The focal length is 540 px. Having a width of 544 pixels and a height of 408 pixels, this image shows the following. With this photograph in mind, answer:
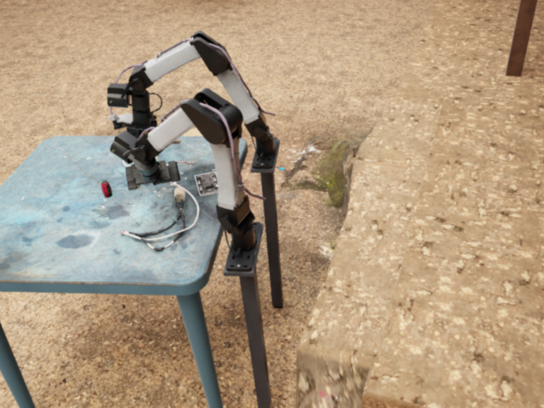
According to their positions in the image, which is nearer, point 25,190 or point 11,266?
point 11,266

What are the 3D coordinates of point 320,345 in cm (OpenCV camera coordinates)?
(15.9, 46.3, 176.3)

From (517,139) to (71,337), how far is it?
2.32 meters

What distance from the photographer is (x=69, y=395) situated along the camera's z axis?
2059 mm

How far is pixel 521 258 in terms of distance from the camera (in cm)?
202.7

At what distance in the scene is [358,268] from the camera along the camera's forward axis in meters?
2.04

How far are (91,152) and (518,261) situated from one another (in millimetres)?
1651

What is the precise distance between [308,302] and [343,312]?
48.7 cm

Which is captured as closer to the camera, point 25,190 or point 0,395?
point 25,190

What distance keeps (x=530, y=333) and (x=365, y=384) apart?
0.58 metres

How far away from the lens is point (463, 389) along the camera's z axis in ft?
5.23

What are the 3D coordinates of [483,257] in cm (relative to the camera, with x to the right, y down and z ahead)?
(81.4, 20.6, 204.5)

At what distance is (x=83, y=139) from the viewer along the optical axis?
2106mm

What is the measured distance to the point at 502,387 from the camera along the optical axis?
158.8 centimetres

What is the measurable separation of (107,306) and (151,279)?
1.09 m

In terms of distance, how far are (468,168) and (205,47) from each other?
1.50 meters

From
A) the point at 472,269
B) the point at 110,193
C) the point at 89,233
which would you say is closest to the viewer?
the point at 89,233

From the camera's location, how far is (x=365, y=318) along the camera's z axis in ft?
6.03

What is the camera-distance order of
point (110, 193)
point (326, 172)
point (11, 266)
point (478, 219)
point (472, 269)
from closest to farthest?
point (11, 266) < point (110, 193) < point (472, 269) < point (478, 219) < point (326, 172)

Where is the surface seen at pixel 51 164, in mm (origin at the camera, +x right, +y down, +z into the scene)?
(-786, -140, 1964)

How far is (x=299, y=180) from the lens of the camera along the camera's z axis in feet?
10.32

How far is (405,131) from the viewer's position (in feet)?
9.34

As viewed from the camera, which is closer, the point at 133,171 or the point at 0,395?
the point at 133,171
